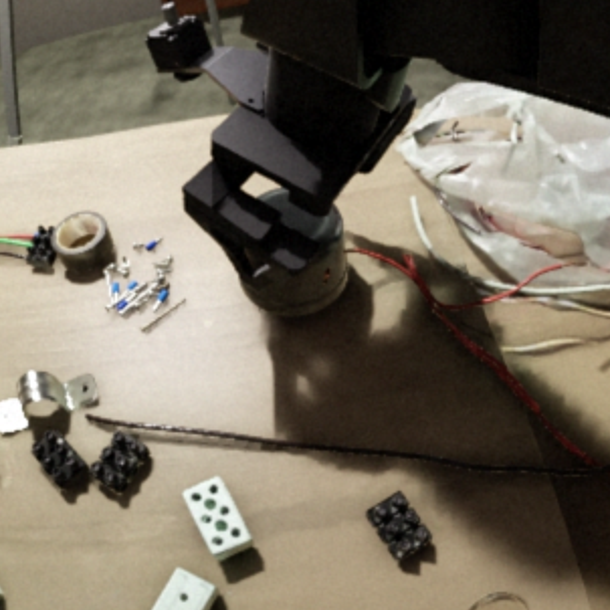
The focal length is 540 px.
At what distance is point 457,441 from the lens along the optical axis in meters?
0.288

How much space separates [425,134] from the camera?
0.427 meters

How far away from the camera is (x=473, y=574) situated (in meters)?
0.245

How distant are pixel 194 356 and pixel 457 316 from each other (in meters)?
0.166

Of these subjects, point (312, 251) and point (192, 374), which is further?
point (192, 374)

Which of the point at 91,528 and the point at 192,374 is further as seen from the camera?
the point at 192,374

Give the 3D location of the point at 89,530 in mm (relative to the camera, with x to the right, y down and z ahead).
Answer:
(-112, 126, 259)

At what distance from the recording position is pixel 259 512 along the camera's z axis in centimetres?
26.9

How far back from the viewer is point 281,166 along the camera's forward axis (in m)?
0.228

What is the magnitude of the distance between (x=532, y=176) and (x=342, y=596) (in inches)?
11.73

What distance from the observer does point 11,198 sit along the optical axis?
407 millimetres

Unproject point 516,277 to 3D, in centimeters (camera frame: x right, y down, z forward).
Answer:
(14.2, -1.5, 34.3)

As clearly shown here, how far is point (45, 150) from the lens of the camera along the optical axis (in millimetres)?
441

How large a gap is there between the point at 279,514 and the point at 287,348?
0.335 feet

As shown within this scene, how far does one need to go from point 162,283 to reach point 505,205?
0.241 m

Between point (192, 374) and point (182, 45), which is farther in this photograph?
point (192, 374)

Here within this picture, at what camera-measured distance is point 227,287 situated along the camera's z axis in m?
0.354
